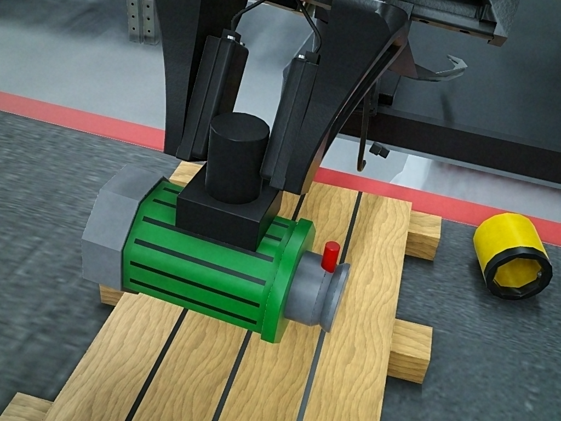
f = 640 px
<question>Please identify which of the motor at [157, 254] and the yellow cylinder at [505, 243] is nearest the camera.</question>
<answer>motor</answer>
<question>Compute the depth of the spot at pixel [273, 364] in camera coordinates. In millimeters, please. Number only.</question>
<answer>336</answer>
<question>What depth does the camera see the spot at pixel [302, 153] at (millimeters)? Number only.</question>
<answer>232</answer>
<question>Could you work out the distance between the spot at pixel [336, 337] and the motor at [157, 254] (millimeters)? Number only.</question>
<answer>138</answer>
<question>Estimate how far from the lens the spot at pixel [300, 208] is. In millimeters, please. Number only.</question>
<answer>446</answer>
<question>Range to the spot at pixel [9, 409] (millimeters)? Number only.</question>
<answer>310</answer>
